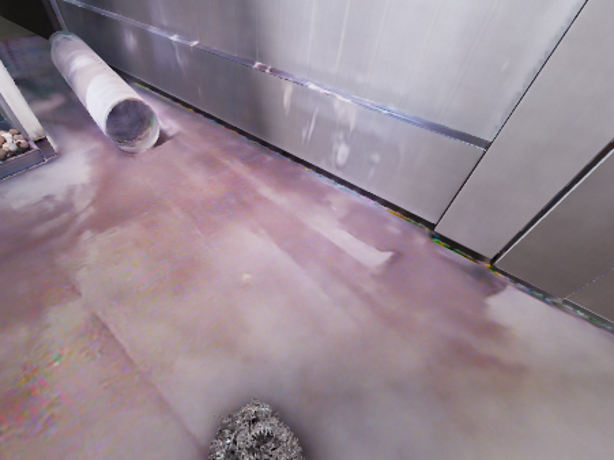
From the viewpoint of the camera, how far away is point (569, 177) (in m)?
0.205

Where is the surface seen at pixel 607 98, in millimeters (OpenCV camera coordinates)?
(144, -61, 182)

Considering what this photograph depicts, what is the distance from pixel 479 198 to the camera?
9.41 inches

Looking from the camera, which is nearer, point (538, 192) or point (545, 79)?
point (545, 79)

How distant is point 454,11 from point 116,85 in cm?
32.6

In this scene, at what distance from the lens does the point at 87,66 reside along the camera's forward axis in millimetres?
350

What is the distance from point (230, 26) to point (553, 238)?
1.108 feet

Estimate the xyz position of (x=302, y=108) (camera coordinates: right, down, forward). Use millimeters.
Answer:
(-12, -112, 298)

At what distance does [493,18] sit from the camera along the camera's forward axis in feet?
0.684

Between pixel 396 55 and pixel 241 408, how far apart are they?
0.265 meters

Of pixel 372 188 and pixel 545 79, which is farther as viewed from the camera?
pixel 372 188

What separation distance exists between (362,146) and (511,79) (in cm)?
10.2

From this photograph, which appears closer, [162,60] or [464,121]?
[464,121]

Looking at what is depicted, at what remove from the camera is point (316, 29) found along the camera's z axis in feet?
0.881

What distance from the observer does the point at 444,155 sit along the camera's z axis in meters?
0.247

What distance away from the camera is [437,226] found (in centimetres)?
27.0

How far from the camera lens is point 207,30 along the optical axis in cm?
33.6

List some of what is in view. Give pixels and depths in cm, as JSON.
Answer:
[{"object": "pipe", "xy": [119, 120], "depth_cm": 38.1}]
